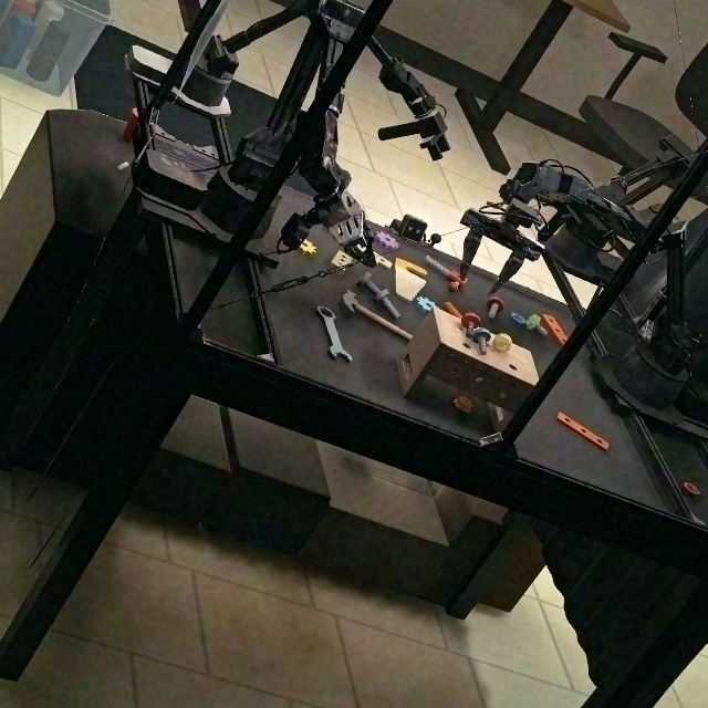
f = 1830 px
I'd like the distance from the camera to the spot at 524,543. 4.20 meters
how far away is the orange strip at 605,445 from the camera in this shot 3.41 meters
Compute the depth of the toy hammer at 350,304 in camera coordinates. 3.28 meters
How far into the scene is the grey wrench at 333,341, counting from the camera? 3.16 meters
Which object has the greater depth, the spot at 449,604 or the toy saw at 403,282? the spot at 449,604
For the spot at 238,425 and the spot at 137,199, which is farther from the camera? the spot at 238,425
